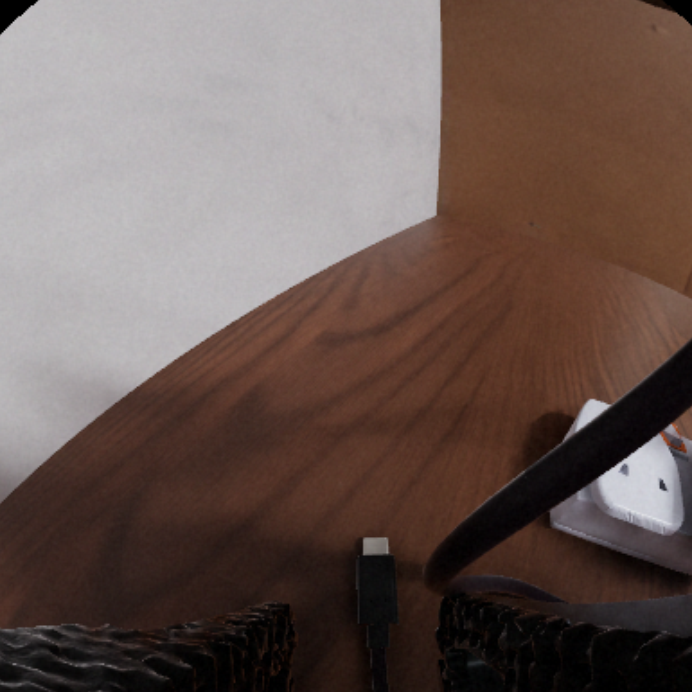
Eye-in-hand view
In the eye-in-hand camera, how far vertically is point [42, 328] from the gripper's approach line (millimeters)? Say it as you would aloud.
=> eighty-two millimetres up
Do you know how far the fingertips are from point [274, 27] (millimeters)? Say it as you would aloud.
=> two hundred eighty-eight millimetres
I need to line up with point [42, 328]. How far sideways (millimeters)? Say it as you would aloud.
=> one hundred forty-one millimetres left
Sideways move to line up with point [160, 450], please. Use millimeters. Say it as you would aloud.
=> eighty-seven millimetres left
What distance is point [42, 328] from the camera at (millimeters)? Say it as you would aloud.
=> one hundred eight millimetres
